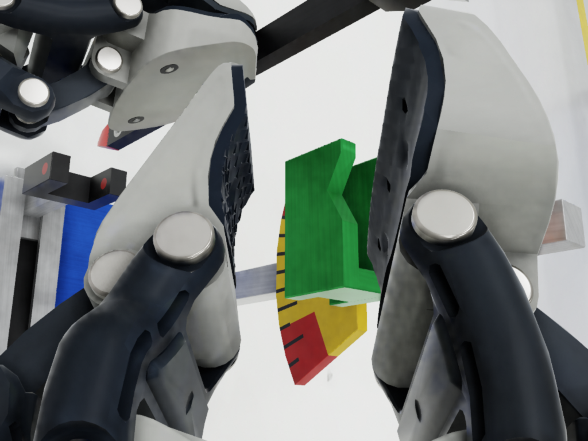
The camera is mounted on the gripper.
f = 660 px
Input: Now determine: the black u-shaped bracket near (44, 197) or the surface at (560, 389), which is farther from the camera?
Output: the black u-shaped bracket near (44, 197)
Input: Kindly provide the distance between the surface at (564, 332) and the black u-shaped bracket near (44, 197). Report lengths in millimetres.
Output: 298 mm
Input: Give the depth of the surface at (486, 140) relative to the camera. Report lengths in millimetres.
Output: 84 mm
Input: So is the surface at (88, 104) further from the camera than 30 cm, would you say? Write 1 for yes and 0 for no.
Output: 0
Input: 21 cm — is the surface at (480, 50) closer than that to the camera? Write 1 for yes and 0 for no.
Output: 1
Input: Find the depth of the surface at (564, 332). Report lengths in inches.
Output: 3.7 in
